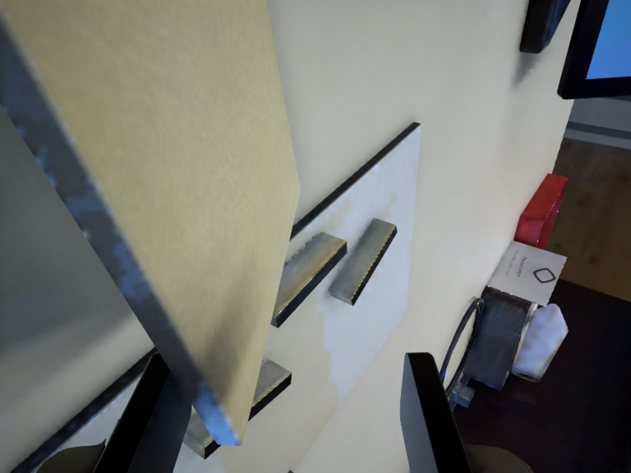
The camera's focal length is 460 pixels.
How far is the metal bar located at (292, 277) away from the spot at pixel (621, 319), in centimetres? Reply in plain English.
The estimated distance from the spot at pixel (621, 319) to the metal bar located at (292, 277) is 119.4 cm.
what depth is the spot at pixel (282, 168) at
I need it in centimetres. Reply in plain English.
The spot at pixel (282, 168) sits 17.7 cm from the camera.
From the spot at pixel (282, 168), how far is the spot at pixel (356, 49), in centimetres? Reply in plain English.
As the crow flies, the spot at pixel (282, 168) to the spot at pixel (356, 49) is 9.2 cm.
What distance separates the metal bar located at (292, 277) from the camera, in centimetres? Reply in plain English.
Relative to the camera, the metal bar located at (292, 277) sits at a depth of 22.0 cm.
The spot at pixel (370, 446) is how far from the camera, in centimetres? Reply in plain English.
Along the camera's viewing axis, the spot at pixel (370, 446) is 51.4 cm out.
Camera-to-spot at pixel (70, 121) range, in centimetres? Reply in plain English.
The spot at pixel (70, 121) has a depth from the camera of 6.2 cm.
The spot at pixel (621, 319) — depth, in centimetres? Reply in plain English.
The spot at pixel (621, 319) has a depth from the camera of 112.1 cm.
